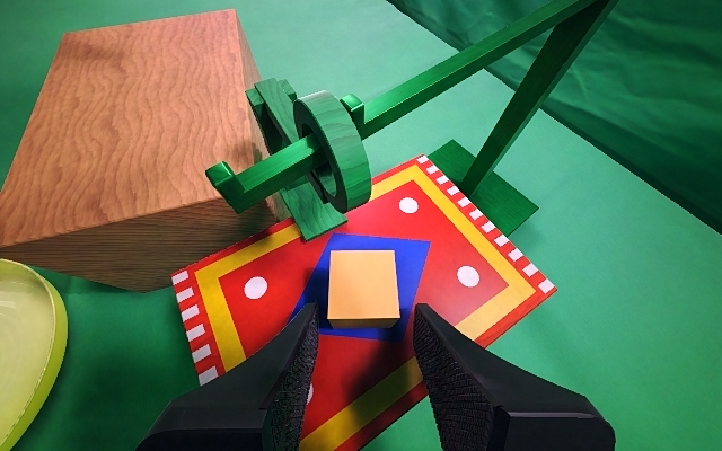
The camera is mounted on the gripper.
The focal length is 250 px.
The real-world distance between the point at 151,369 and the orange cube block @ 369,273 is approximately 21 centimetres.
The real-world distance between the hanger @ 346,187 and the green stand @ 457,164 is approximately 23 centimetres.
The real-world distance between the point at 466,410 and the point at 349,405 is approximately 7 centimetres.
The real-world distance between the point at 504,222 and the point at 439,273 is approximately 13 centimetres.
